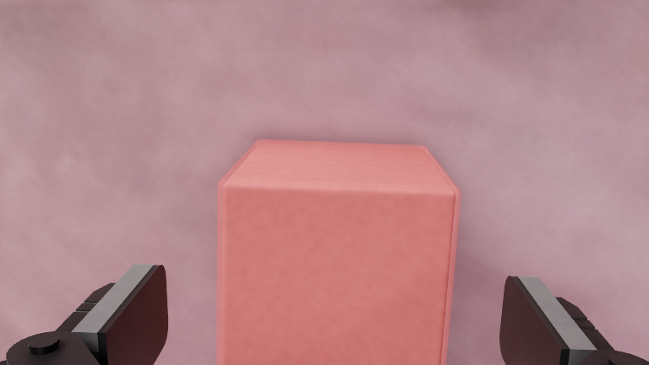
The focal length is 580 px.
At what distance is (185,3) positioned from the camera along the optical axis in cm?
22.1

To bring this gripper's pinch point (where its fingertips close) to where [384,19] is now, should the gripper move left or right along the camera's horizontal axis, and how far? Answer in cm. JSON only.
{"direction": "right", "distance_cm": 2.0}

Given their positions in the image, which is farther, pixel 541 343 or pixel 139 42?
pixel 139 42

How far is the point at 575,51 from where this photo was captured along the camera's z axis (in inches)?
8.70

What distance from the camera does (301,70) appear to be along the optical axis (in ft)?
0.742

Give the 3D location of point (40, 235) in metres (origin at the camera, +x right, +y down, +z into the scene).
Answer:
(-0.121, 0.023, 0.246)

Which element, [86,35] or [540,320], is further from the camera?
[86,35]

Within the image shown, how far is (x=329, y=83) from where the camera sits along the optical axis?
8.93 inches

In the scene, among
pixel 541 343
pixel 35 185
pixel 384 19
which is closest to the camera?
pixel 541 343

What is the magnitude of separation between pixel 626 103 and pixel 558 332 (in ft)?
0.481

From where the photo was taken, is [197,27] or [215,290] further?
[215,290]

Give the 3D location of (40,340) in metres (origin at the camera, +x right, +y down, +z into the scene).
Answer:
(-0.050, 0.028, 0.101)

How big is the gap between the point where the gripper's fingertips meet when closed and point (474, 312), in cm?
11.7

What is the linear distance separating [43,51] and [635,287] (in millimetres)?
261

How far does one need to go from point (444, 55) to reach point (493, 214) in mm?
68

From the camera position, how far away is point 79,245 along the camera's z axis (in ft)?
0.809

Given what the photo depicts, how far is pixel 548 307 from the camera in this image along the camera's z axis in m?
0.123

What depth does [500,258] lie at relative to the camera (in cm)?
24.2

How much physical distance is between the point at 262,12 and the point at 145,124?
6.5 centimetres

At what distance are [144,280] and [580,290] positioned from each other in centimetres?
18.9

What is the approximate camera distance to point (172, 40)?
225 millimetres

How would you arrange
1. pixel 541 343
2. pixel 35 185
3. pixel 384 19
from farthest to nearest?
pixel 35 185 > pixel 384 19 > pixel 541 343

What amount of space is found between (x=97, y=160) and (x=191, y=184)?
40mm

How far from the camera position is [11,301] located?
25.4 cm

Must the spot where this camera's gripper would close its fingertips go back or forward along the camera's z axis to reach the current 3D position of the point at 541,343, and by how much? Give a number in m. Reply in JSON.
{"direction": "back", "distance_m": 0.035}

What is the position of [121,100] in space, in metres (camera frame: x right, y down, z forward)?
(-0.081, -0.033, 0.231)

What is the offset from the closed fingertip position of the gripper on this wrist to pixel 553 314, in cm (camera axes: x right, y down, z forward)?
(4.5, -0.2, -3.2)
